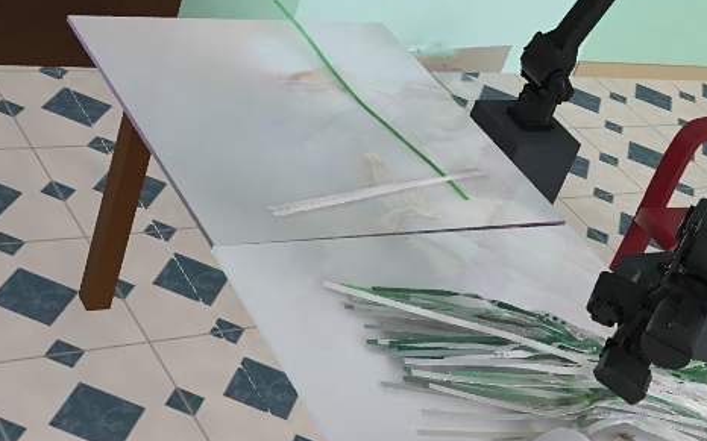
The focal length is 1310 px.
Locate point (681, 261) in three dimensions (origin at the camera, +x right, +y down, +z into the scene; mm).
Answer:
(366, 46, 1448)

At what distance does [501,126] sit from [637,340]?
0.744 meters

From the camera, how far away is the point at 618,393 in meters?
1.500

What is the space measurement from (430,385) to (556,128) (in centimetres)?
83.0

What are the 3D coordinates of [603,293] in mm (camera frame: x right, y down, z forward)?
(292, 85, 1521)

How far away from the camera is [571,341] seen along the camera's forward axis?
5.583 feet

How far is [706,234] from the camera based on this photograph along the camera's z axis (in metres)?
1.417

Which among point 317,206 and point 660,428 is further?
point 317,206

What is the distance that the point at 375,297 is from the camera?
1662 millimetres

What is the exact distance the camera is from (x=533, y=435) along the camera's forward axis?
1.552 meters

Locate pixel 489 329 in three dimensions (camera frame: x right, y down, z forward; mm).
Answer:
(171, 138, 1642)

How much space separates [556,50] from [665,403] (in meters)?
0.703

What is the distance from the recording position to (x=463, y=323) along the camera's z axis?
5.399 ft

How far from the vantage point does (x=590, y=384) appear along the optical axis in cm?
162.9

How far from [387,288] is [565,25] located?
68.3 cm

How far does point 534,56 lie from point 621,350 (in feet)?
2.532

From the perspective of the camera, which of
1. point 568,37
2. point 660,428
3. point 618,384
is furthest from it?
point 568,37

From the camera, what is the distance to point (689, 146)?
2.618 metres

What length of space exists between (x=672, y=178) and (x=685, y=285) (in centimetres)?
125.3

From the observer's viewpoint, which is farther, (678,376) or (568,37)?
(568,37)

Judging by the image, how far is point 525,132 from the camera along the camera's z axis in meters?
2.211

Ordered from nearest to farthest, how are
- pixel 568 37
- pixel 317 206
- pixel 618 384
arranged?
1. pixel 618 384
2. pixel 317 206
3. pixel 568 37

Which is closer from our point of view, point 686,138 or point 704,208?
point 704,208
